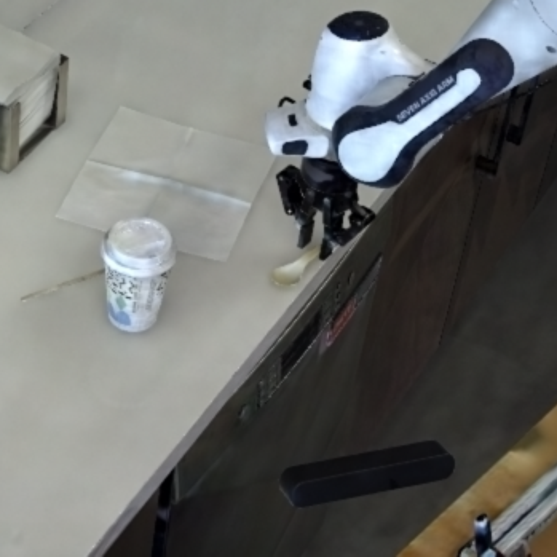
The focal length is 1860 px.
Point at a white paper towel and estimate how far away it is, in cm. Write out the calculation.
Location: (128, 182)
Edge pixels: (86, 161), (250, 207)
Span in the image = sqrt((250 - 86)^2 + (207 - 161)^2) = 170 px
Real span: about 22.9 cm
Depth = focal length * real span / span in the image = 1860 * 22.9 / 170 = 250.6 cm
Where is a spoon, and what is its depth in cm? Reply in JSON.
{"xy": [292, 273], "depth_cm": 234.7}
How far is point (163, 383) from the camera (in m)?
2.190
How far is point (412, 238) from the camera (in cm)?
281.9
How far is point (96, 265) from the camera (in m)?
2.334
